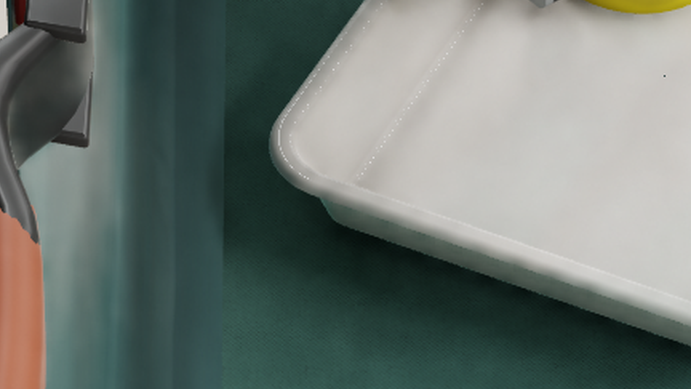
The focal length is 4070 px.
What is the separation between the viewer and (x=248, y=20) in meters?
1.71

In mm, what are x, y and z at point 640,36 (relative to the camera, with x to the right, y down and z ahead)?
(124, -66, 1703)

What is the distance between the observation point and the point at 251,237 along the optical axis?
1616mm

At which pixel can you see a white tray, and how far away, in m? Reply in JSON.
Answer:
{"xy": [488, 130], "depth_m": 1.660}

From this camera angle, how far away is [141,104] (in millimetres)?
1585

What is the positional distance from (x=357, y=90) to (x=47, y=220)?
0.58 m

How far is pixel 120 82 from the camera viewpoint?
4.959 feet

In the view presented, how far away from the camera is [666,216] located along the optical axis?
5.331 ft

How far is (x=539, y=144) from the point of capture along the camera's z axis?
1.65 metres

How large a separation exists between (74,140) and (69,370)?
0.33 metres

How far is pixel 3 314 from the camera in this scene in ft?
2.52

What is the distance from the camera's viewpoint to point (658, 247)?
1.61 metres

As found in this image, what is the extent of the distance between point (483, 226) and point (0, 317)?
86.1cm

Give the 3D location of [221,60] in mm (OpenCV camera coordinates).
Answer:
(-51, -55, 1684)

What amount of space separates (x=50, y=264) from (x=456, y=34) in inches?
25.15
